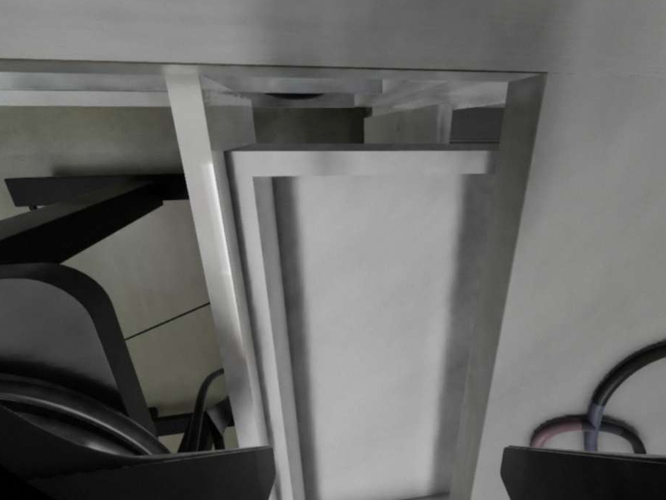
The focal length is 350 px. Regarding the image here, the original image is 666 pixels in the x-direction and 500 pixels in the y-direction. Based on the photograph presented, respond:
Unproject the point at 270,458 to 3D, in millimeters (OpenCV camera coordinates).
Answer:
(-19, 65, 106)

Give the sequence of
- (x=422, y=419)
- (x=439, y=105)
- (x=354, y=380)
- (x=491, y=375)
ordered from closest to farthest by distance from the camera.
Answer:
1. (x=491, y=375)
2. (x=439, y=105)
3. (x=354, y=380)
4. (x=422, y=419)

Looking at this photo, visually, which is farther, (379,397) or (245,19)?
(379,397)

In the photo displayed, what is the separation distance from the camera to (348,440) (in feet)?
1.593

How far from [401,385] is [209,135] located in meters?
0.390

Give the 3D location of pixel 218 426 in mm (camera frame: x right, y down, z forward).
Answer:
(-101, 161, 316)

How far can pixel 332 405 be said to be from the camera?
46.3 cm

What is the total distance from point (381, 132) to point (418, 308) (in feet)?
1.397

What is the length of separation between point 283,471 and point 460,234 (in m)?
0.318

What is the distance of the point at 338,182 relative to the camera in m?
0.373

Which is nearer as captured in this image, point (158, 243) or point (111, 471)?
point (111, 471)

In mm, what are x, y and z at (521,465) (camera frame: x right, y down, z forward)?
(53, 61, 87)

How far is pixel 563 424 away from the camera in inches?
9.41

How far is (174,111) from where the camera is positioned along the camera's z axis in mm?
209

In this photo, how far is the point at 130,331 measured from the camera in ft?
3.956

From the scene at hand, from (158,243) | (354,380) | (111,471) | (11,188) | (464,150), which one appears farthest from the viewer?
(158,243)

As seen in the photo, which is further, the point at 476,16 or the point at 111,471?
the point at 476,16

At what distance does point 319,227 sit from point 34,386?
10.57 inches

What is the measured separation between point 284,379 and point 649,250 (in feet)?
1.057

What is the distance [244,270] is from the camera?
270mm

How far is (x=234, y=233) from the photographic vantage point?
0.255 metres

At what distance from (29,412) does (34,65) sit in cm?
15.0

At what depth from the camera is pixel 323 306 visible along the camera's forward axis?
41.6 centimetres
